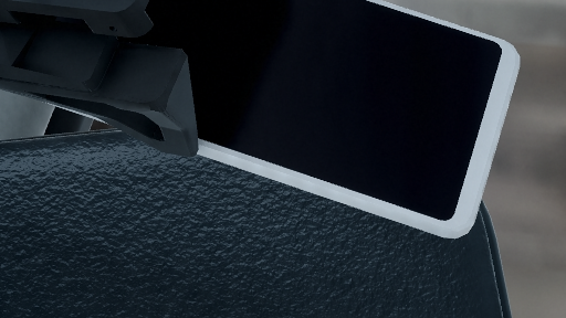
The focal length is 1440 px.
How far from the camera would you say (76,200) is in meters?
0.614

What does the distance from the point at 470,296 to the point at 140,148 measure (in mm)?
155

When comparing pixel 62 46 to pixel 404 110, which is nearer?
pixel 62 46

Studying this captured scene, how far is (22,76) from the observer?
0.443 m

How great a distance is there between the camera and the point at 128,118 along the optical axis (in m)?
0.487

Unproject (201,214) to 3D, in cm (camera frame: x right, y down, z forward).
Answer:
(-3.4, 2.4, 61.3)

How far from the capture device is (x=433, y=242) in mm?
612

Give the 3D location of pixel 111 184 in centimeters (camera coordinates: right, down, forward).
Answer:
(-7.3, 1.1, 61.7)

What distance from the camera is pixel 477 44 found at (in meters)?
0.521

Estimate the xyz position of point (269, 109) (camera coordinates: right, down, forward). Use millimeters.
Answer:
(-5, -17, 507)

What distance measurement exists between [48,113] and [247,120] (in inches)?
17.05

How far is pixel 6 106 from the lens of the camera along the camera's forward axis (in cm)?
87.6

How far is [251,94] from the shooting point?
510mm

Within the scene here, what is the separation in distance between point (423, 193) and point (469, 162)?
20 mm

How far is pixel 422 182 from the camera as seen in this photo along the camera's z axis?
49.8 cm

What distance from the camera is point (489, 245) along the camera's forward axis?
620 mm

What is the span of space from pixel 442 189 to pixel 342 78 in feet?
0.178

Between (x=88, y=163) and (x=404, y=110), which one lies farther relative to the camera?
(x=88, y=163)

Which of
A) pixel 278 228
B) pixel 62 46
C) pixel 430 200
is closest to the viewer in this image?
pixel 62 46

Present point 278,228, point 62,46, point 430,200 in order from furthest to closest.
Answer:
point 278,228, point 430,200, point 62,46

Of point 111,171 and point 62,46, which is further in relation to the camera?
point 111,171

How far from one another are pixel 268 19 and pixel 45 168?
0.148 metres

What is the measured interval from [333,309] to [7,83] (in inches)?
7.93
